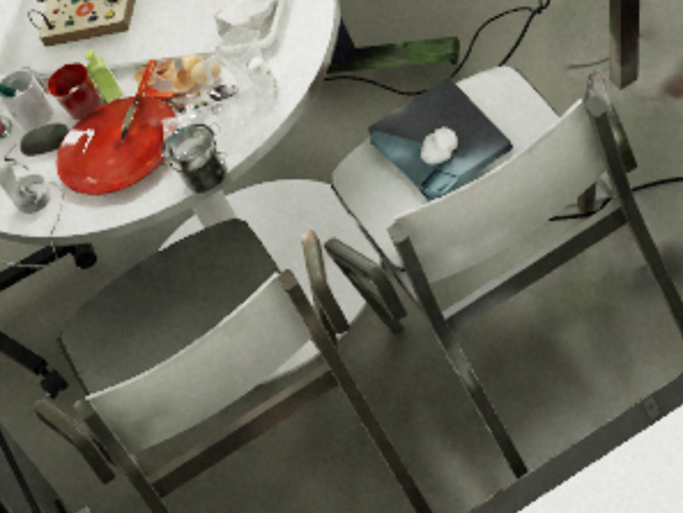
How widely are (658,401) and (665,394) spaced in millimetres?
19

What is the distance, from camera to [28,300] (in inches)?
207.25

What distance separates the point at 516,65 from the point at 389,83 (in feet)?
1.045

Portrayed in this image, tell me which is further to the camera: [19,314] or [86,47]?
[19,314]

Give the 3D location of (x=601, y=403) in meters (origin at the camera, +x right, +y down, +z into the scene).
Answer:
(0.526, 0.298, 4.469)

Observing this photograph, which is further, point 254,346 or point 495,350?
point 495,350

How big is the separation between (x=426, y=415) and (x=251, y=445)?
15.49 inches

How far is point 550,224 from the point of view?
4831 millimetres

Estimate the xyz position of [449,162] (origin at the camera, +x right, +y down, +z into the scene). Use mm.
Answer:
(214, -186, 4366)

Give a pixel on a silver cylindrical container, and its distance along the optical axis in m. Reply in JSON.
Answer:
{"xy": [194, 150], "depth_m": 4.201}

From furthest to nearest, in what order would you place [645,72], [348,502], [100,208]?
[645,72] → [348,502] → [100,208]

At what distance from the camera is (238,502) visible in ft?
15.223

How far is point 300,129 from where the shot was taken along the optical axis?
17.429 ft

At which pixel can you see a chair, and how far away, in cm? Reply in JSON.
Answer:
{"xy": [536, 173], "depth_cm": 398.0}

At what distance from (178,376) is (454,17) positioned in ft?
5.695

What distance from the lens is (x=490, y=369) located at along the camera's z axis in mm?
4629

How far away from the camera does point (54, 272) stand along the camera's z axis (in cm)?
529.5

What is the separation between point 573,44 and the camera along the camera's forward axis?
5168 mm

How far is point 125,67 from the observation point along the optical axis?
4510 mm
